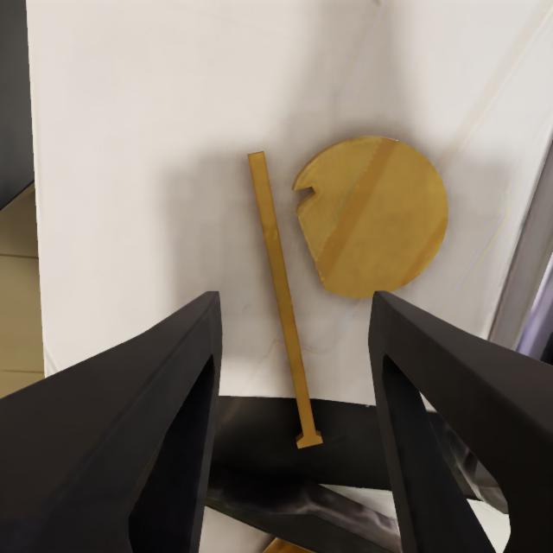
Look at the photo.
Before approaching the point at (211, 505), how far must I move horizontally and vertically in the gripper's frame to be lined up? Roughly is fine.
0.03 m to the left / 0.10 m down.
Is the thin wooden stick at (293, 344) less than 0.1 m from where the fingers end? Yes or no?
Yes.
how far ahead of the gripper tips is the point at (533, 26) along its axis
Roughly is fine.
0.07 m.
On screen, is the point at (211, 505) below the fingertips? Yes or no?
Yes.
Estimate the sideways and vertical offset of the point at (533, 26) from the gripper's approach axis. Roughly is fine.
0.07 m to the right / 0.05 m up.
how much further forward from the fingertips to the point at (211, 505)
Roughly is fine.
0.02 m.
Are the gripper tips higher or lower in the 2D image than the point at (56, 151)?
Lower.
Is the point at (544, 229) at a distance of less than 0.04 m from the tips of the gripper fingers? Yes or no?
No.
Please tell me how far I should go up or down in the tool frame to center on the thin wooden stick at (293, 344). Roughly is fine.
0.04 m down.
